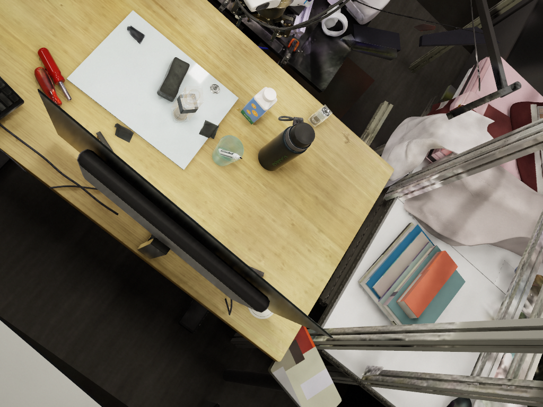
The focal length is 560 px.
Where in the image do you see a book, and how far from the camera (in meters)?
(439,276), 1.776 meters

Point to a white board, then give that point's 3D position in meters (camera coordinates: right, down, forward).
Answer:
(123,75), at (-0.416, -0.361, 1.586)

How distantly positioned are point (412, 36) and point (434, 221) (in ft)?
5.21

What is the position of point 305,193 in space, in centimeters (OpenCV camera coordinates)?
(10.5, -3.2, 174.8)

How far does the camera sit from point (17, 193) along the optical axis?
83.16 inches

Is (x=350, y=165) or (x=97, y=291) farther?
(x=97, y=291)

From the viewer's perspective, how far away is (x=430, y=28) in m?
2.19

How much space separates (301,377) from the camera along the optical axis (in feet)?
5.36

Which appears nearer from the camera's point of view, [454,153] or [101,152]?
[101,152]

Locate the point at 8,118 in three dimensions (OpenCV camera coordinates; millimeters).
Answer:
(-672, -217, 1438)

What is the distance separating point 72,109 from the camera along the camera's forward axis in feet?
4.96

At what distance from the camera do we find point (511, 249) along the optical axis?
2.10 meters

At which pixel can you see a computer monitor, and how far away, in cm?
[116, 187], 111.8 cm

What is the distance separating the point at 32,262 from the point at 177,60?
98.8 cm

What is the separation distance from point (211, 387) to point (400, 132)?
123.6 centimetres

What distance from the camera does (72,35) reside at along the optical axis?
155.5 centimetres

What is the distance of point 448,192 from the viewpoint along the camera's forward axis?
6.311 feet

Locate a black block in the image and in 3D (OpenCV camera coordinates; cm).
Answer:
[181, 66], at (-26.1, -39.8, 163.3)

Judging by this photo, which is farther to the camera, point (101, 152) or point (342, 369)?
point (342, 369)

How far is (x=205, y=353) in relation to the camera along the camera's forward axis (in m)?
2.27

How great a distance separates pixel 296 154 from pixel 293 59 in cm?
47.2
